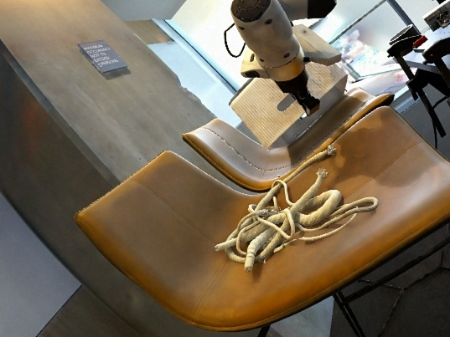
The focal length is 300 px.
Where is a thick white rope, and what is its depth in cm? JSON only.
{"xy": [325, 197], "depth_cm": 50.4}
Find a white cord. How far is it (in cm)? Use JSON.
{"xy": [345, 214], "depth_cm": 37.0}
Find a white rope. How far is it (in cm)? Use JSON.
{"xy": [290, 218], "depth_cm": 48.3}
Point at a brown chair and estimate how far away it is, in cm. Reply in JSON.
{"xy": [140, 227], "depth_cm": 48.6}
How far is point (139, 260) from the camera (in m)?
0.432
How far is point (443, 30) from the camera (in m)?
0.447
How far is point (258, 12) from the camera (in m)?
0.385
